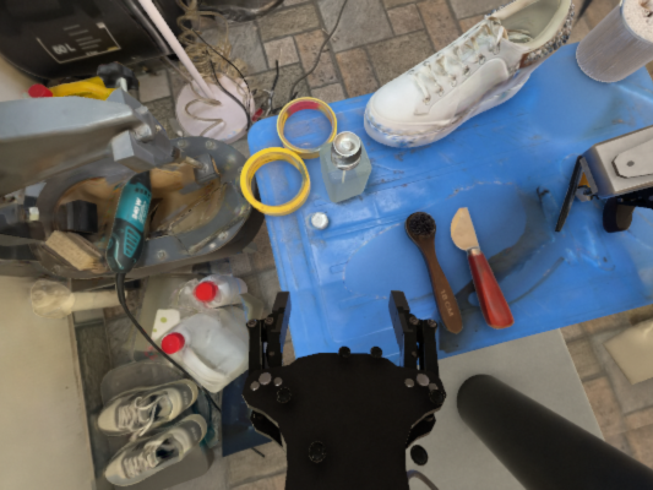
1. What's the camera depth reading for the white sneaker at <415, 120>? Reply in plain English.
35.6cm or so.
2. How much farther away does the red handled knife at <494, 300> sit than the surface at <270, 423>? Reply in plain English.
Approximately 21.2cm.
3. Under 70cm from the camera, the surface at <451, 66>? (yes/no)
yes
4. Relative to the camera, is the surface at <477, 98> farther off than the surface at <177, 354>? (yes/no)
no
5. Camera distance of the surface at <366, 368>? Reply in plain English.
It's about 12.3cm away.
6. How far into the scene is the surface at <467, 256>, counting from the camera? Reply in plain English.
36.4cm.
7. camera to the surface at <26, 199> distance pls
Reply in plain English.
About 46.5cm from the camera.
